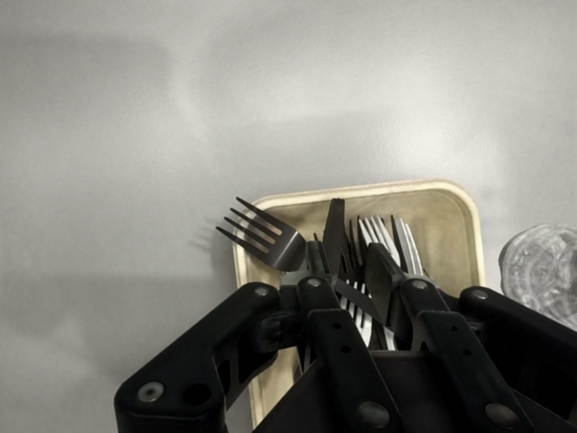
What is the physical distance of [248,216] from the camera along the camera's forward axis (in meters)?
0.211

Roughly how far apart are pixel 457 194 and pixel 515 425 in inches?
6.60

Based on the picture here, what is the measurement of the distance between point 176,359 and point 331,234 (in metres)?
0.133

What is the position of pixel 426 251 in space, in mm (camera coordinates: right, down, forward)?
(99, 25, 254)

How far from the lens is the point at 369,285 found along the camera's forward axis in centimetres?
16.5

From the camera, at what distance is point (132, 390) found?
0.253ft

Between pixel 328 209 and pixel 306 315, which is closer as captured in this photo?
pixel 306 315

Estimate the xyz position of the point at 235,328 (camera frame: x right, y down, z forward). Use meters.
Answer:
(-0.015, 0.031, 0.100)

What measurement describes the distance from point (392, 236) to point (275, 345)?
0.167 m

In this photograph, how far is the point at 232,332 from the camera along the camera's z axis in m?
0.098

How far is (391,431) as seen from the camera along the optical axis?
6.5 centimetres

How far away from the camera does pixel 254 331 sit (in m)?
0.117

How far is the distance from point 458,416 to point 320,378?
30 mm

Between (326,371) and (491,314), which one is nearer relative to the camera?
(326,371)

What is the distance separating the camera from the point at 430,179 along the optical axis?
219 millimetres

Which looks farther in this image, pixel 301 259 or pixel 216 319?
pixel 301 259

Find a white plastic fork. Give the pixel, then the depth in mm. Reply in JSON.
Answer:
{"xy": [386, 237], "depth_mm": 245}

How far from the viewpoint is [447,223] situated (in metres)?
0.235
